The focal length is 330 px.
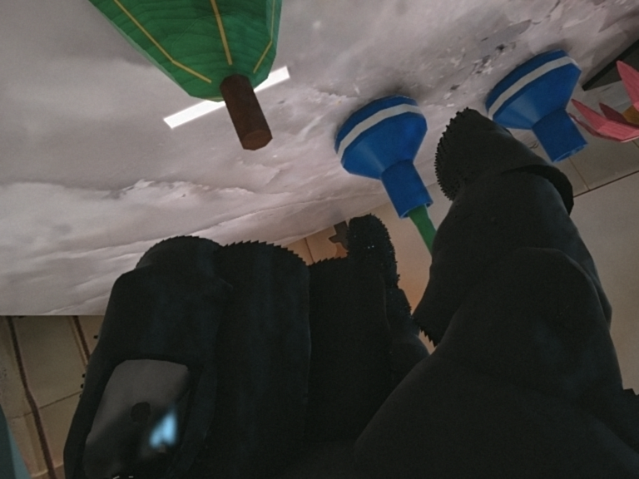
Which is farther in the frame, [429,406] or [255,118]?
[255,118]

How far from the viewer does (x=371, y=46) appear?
0.23 metres

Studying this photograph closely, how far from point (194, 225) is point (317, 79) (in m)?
0.22

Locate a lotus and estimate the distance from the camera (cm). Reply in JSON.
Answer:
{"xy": [614, 124], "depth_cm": 34.5}

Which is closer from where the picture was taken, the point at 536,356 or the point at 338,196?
the point at 536,356

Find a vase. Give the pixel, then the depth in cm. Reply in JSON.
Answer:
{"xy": [386, 134], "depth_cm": 27.9}

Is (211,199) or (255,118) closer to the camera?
(255,118)

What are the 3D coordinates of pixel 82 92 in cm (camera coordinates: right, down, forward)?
(-12.4, -7.7, 17.4)

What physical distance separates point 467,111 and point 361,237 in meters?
0.06

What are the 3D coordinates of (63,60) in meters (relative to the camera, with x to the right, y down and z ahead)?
(-0.119, -0.083, 0.155)

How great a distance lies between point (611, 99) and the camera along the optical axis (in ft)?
1.84

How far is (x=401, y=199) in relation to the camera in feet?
0.96

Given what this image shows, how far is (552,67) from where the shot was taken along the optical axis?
313 millimetres

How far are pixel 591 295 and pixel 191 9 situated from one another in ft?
0.44

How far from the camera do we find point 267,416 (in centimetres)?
4.5

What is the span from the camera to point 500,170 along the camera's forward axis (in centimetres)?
6.5

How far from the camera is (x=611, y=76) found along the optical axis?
43.2cm

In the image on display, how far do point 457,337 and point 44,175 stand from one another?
268 mm

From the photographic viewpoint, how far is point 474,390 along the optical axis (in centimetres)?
3.7
